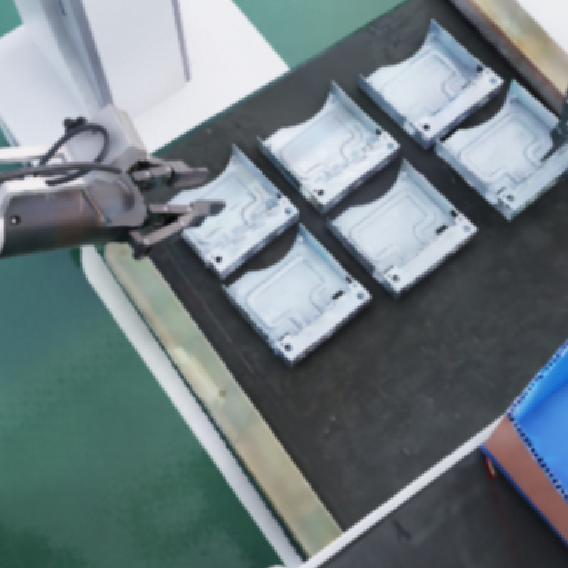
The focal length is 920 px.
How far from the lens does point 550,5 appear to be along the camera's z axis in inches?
46.57

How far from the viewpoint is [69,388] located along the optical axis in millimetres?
1783

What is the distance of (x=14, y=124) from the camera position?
1.689m

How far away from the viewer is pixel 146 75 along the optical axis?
1.611 meters

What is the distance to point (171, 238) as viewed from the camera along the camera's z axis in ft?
2.815

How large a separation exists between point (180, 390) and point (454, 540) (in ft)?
1.267

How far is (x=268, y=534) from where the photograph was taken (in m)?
0.931

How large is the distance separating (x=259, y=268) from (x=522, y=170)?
0.970 feet

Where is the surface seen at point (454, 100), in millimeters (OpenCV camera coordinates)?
(184, -200, 1058)

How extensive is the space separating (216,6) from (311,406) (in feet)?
3.508

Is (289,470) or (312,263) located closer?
(289,470)

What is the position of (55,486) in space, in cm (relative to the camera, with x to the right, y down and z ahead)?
(-44.0, 39.1, 170.8)

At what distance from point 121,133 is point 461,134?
433 millimetres

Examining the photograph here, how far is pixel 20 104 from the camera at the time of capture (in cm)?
170.4

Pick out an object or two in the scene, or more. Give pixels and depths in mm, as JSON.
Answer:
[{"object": "silver metal accessory", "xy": [488, 158], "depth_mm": 1024}]

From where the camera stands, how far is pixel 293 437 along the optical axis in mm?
933
